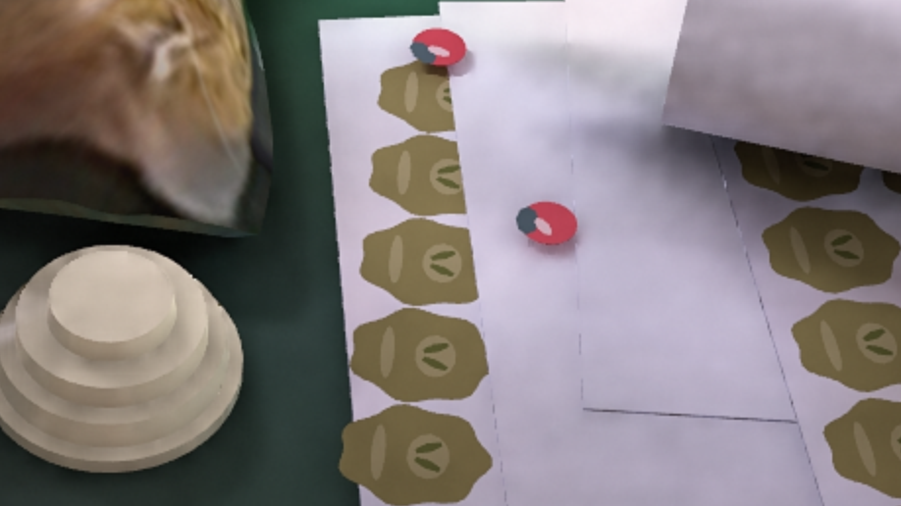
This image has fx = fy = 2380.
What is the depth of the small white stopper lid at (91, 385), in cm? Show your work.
True size ≈ 6.7 cm
Endpoints: (27, 449), (197, 280)
Apparent size = √((197 - 27)² + (449 - 280)²) = 240 px
Distance from the camera = focal length · true size / apparent size = 2380 · 6.7 / 240 = 66.4 cm
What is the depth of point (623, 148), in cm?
75.5
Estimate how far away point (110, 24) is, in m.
0.699
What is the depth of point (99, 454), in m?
0.653
